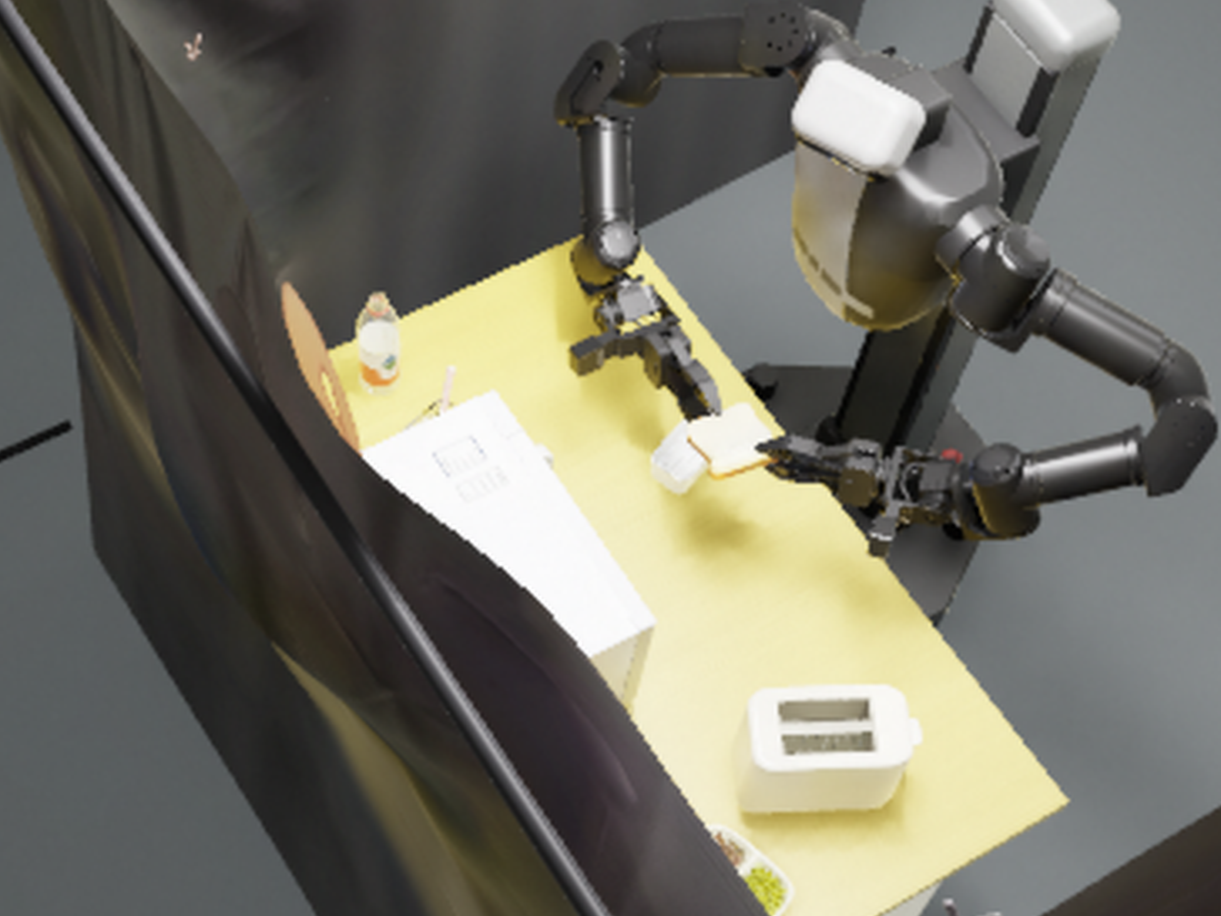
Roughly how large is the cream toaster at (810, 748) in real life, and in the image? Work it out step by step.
True size ≈ 25.1 cm
Endpoints: (732, 748), (912, 748)
Apparent size = 912 - 732 = 180 px
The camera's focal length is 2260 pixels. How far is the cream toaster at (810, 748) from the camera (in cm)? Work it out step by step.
Distance = focal length * true size / apparent size = 2260 * 25.1 / 180 = 315.1 cm
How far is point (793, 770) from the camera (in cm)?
305.7
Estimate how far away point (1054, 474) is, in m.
3.03
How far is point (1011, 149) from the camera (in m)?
3.06
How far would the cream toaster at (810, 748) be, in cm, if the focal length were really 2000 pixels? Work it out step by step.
Distance = focal length * true size / apparent size = 2000 * 25.1 / 180 = 278.9 cm
